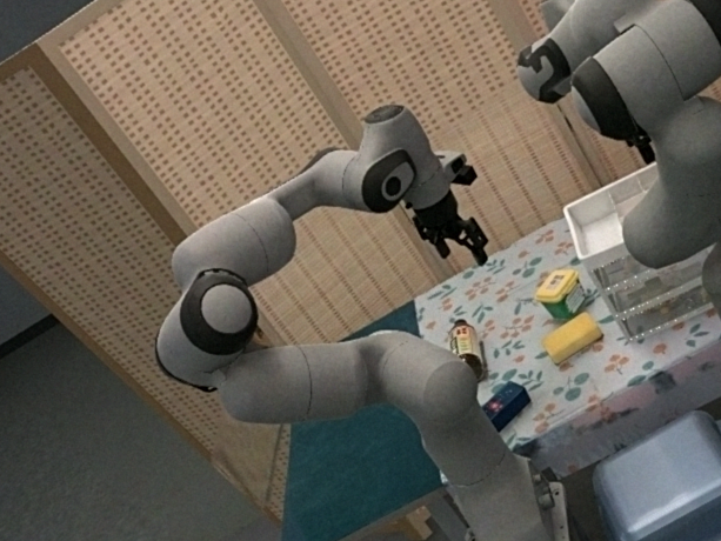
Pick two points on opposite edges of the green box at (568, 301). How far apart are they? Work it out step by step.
True size ≈ 8.5 cm
Opposite edges: (550, 314), (584, 291)
Apparent size = sqrt((584 - 550)^2 + (314 - 291)^2) = 41 px
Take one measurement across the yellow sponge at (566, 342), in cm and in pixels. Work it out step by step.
True size ≈ 11.2 cm
Opposite edges: (548, 354), (596, 323)
Apparent size = sqrt((596 - 548)^2 + (354 - 323)^2) = 57 px
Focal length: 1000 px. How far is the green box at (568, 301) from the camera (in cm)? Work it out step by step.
Distance from the camera = focal length * true size / apparent size = 1000 * 8.5 / 41 = 207.3 cm
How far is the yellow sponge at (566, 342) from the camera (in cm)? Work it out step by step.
Distance from the camera = focal length * true size / apparent size = 1000 * 11.2 / 57 = 196.5 cm
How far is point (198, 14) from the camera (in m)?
2.325
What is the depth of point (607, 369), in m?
1.875
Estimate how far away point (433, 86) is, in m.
2.494
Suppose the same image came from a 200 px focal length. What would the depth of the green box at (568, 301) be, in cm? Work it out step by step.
Distance from the camera = focal length * true size / apparent size = 200 * 8.5 / 41 = 41.5 cm
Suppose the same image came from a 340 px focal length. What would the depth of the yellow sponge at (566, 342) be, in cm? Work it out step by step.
Distance from the camera = focal length * true size / apparent size = 340 * 11.2 / 57 = 66.8 cm
